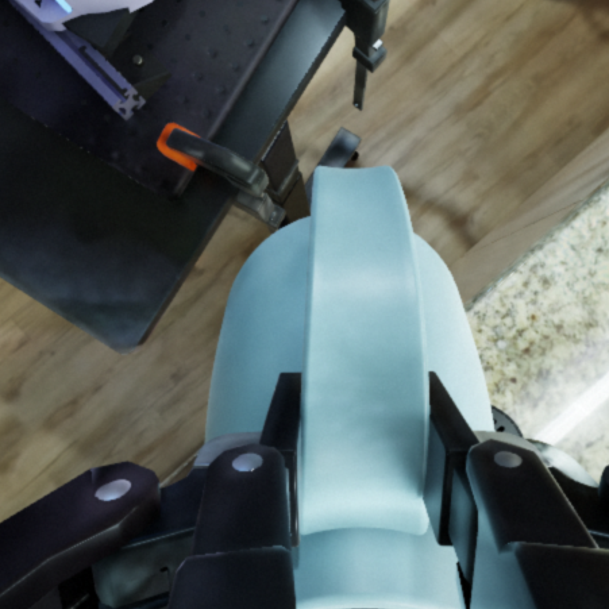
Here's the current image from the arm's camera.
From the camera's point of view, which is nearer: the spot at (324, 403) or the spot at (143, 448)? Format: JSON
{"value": "spot at (324, 403)"}

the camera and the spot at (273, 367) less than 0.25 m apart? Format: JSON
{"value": true}

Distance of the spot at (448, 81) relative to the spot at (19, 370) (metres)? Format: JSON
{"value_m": 1.62}

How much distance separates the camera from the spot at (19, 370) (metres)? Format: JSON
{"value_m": 1.34}

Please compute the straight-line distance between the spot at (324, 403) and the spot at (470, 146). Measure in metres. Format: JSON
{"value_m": 1.38}

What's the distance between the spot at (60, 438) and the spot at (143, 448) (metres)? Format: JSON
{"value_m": 0.27}

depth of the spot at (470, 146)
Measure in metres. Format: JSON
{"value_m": 1.26}

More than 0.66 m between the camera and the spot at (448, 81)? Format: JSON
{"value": true}

